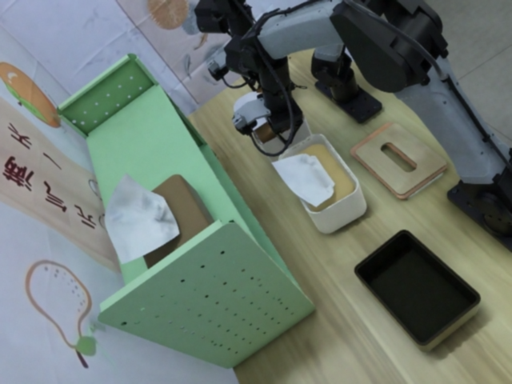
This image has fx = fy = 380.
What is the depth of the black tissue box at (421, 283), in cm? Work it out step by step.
Actual span ≈ 12.2 cm
Edge pixels: (388, 313), (445, 263)
Span in the image = √((445 - 388)² + (313 - 263)²) = 76 px
Distance from the camera = focal length × actual span / span in the image = 380 × 12.2 / 76 = 61.0 cm
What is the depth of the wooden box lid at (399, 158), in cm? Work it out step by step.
Actual span ≈ 11.6 cm
Edge pixels: (381, 178), (418, 139)
Span in the image = √((418 - 381)² + (178 - 139)²) = 54 px
Distance from the camera = focal length × actual span / span in the image = 380 × 11.6 / 54 = 81.6 cm
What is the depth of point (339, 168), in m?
0.756
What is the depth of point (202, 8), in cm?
83.7
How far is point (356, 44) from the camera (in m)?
0.456
